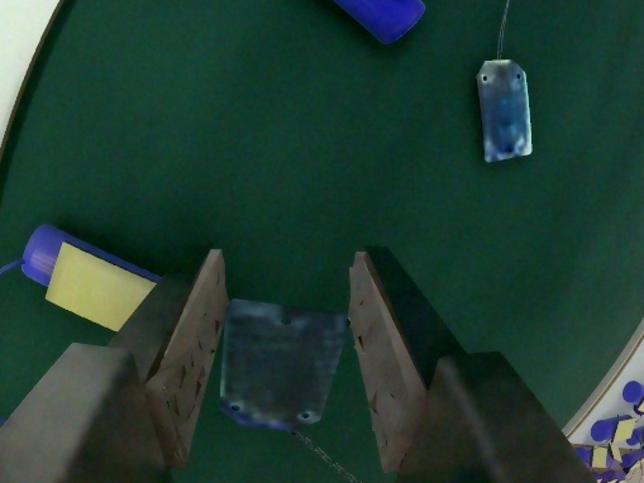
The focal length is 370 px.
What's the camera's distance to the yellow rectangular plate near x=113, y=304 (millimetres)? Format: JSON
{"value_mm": 93}
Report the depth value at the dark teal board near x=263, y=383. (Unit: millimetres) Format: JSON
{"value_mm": 77}
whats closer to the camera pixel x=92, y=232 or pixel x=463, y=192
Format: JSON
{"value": "pixel x=92, y=232"}
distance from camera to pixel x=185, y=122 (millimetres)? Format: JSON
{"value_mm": 102}
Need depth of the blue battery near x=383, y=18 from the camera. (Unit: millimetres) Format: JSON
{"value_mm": 89}
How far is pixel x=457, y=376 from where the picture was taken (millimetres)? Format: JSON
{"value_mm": 31}
